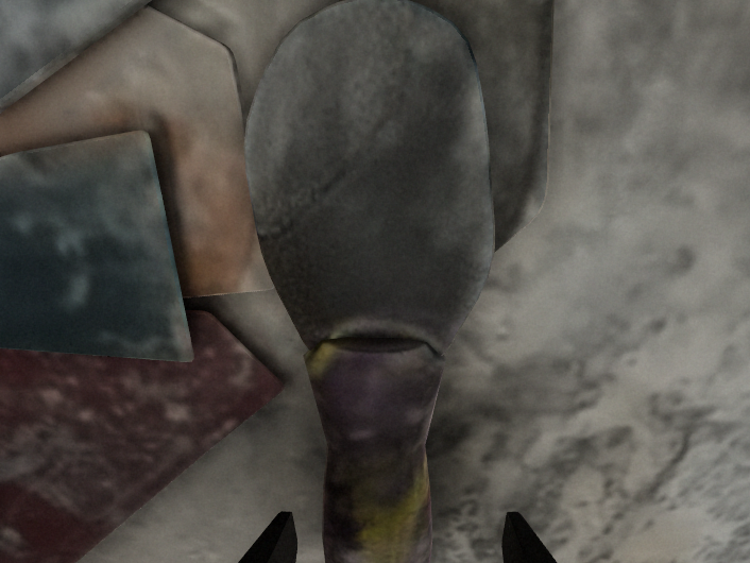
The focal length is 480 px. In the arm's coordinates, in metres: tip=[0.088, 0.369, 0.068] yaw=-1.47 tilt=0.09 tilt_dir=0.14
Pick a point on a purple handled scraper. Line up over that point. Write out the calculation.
Purple handled scraper: at (362, 243)
Spot straight below the gripper: (400, 503)
Offset right in the picture ≈ -0.008 m
Offset up in the picture ≈ 0.072 m
Picture right, in the arm's axes = (cos(yaw), sin(yaw)) = (cos(-1.47), sin(-1.47)) = (0.101, -0.995)
Picture up, in the arm's axes = (-sin(yaw), cos(yaw)) = (0.995, 0.101)
Move = offset right · picture right + offset up · picture up = -0.008 · (0.101, -0.995) + 0.072 · (0.995, 0.101) = (0.071, 0.015) m
Goal = tip + move = (0.088, 0.369) + (0.071, 0.015) = (0.159, 0.384) m
Distance to move = √(0.071² + 0.015²) = 0.073 m
Lined up before the move (within 0.02 m)? 0.073 ≥ 0.02, so no
